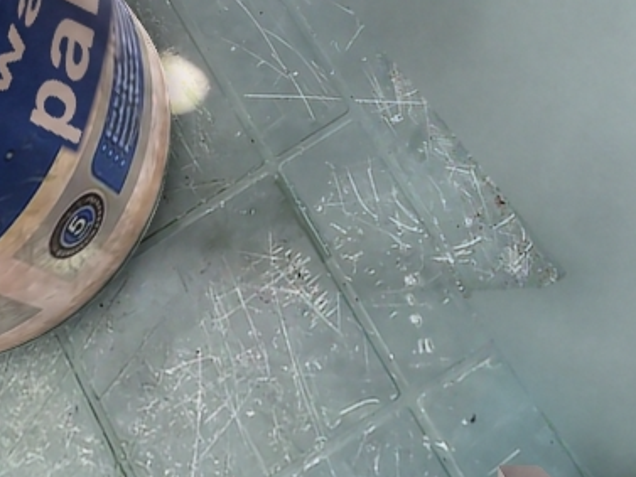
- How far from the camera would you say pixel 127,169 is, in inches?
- About 15 in
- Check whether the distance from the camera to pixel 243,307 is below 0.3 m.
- No
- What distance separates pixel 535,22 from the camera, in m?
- About 0.39 m
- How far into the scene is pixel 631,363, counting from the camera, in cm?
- About 35 cm
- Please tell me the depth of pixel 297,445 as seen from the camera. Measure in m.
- About 0.37 m
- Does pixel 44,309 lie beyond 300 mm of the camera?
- Yes
